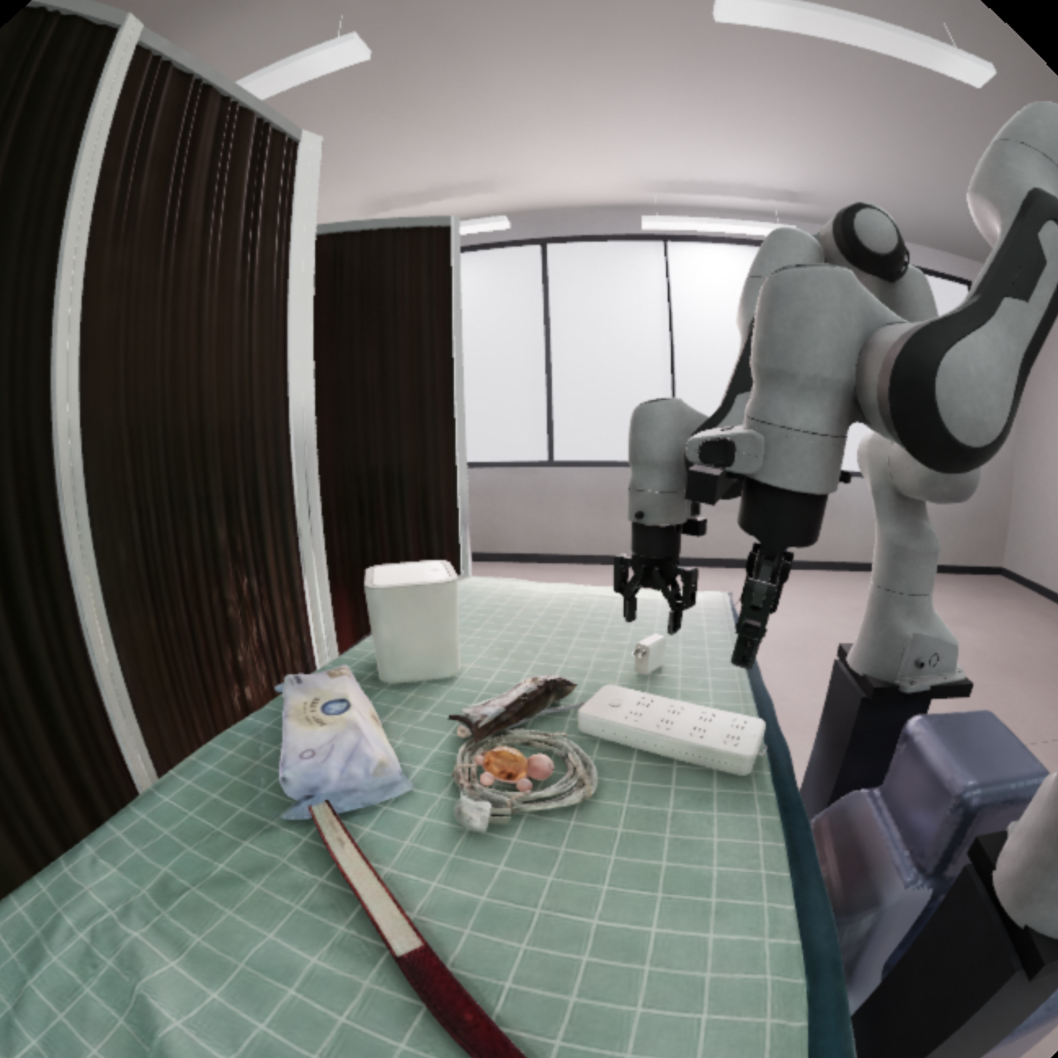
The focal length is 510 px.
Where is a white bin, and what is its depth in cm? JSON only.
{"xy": [399, 609], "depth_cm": 72.1}
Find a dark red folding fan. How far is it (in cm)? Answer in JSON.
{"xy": [474, 1021], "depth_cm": 24.0}
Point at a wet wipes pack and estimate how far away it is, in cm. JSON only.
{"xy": [364, 764], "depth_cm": 49.6}
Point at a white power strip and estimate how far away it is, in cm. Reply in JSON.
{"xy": [743, 740], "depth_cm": 51.4}
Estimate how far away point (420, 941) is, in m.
0.30
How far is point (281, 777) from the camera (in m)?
0.46
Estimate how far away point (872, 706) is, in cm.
61.6
